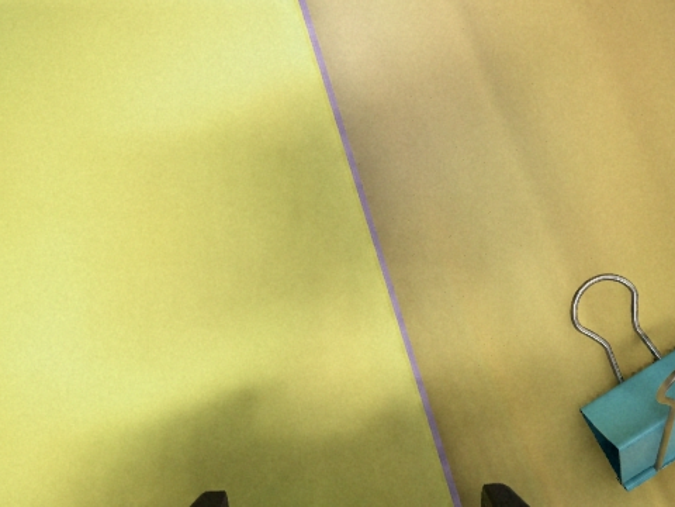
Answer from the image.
(1) Could you estimate how far the purple paper sheet seen at (343,138) is from the camera, in centimetres?
Solution: It's roughly 18.3 centimeters from the lens.
(2) Could you estimate how far the surface at (550,141) is from the camera, in centimetres?
Solution: It's roughly 18.9 centimeters from the lens.
(3) Could you estimate how far the surface at (540,473) is from the camera, in centimetres?
Solution: It's roughly 19.4 centimeters from the lens.
(4) Could you estimate how far the surface at (326,218) is from the camera, in centimetres?
Solution: It's roughly 18.1 centimeters from the lens.
(5) Could you estimate how far the surface at (158,452) is from the camera, in centimetres?
Solution: It's roughly 18.1 centimeters from the lens.
(6) Could you estimate how far the surface at (106,461) is from the camera, in centimetres?
Solution: It's roughly 18.0 centimeters from the lens.
